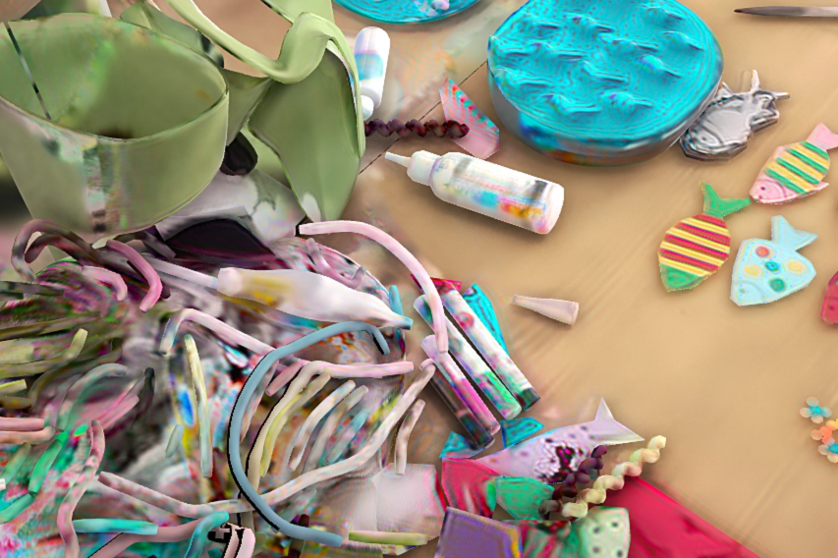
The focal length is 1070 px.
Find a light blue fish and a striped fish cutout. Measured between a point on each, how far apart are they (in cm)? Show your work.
Light blue fish: pixel (751, 281), depth ~ 60.0 cm
Striped fish cutout: pixel (684, 249), depth ~ 61.8 cm
Difference in the image plane ~ 3.7 cm
Depth difference = 61.8 - 60.0 = 1.8 cm
Total distance = sqrt(difference in the image plane**2 + depth difference**2) = sqrt(3.7**2 + 1.8**2) = 4.1 cm
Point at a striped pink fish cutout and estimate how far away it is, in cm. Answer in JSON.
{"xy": [802, 161], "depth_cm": 64.6}
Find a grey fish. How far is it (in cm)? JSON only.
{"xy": [719, 126], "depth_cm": 66.8}
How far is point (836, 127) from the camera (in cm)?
66.3
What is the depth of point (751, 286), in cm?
59.8
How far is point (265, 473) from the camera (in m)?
0.529
